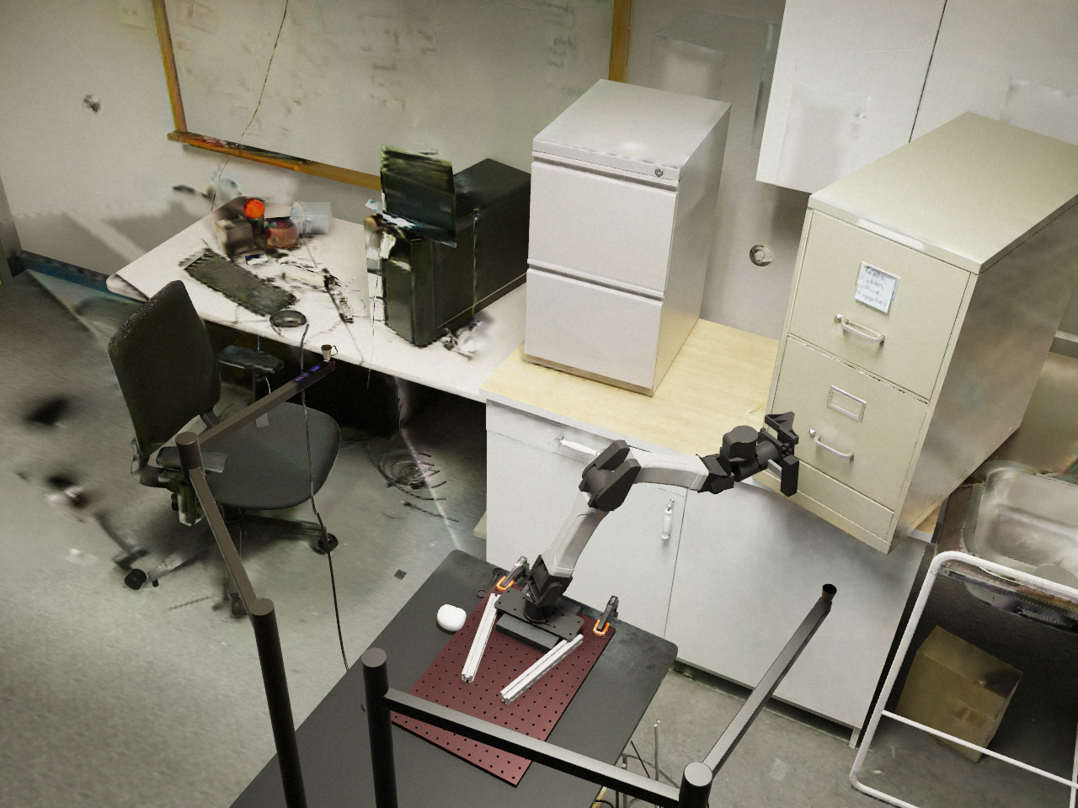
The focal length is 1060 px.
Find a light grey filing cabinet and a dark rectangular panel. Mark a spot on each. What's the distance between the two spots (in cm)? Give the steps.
Light grey filing cabinet: pixel (593, 280), depth ≈ 278.0 cm
Dark rectangular panel: pixel (424, 203), depth ≈ 311.7 cm
Gap across the image ≈ 54.9 cm
Depth gap = 311.7 - 278.0 = 33.7 cm
Total distance = √(gap across the image² + depth gap²) = √(54.9² + 33.7²) = 64.4 cm
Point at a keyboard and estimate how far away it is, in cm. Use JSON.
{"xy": [276, 297], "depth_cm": 358.6}
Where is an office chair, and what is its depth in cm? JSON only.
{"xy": [153, 375], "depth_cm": 305.0}
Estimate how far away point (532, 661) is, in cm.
231.3
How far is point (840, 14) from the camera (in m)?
2.647
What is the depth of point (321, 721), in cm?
218.3
